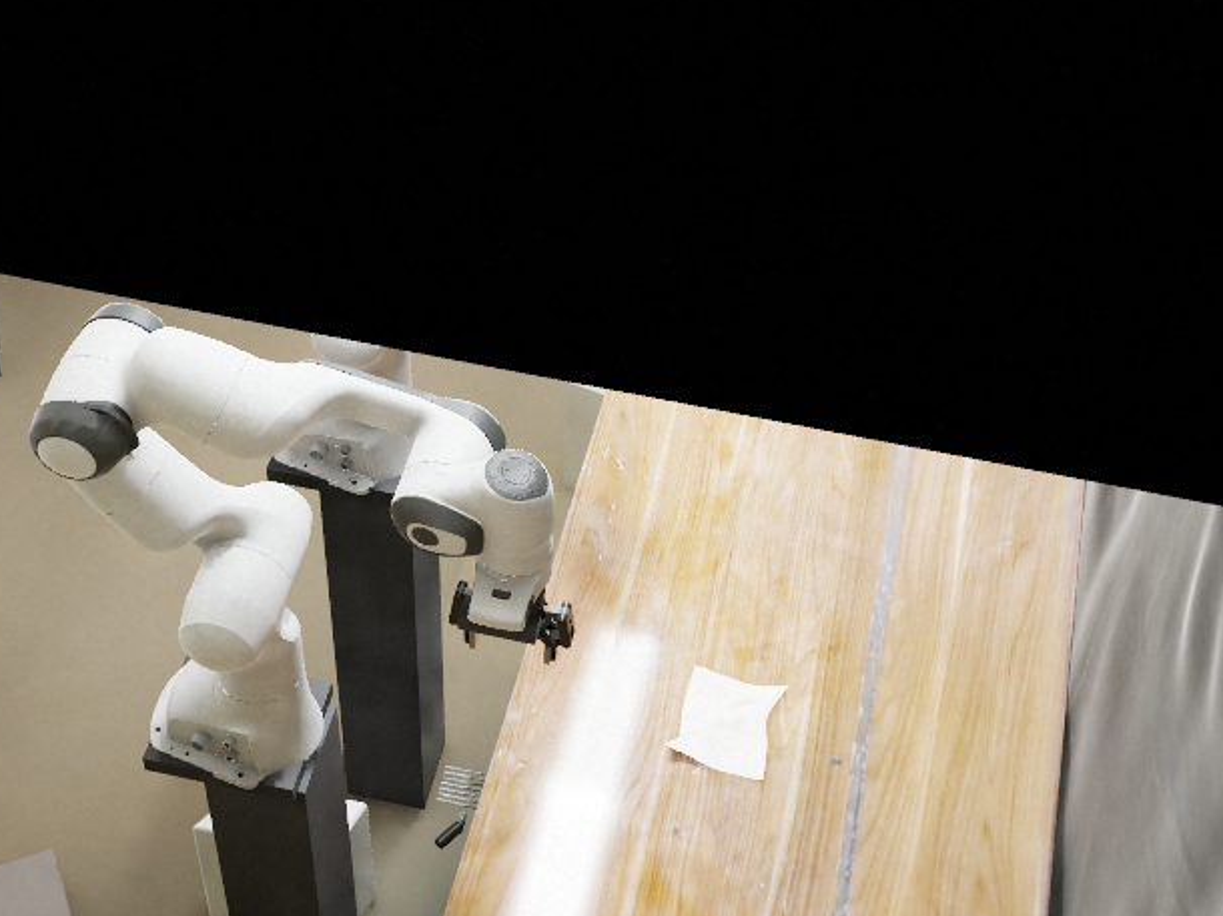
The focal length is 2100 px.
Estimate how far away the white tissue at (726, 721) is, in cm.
280.0
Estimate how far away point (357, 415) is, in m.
2.37
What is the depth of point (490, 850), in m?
2.68
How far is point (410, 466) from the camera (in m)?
2.33
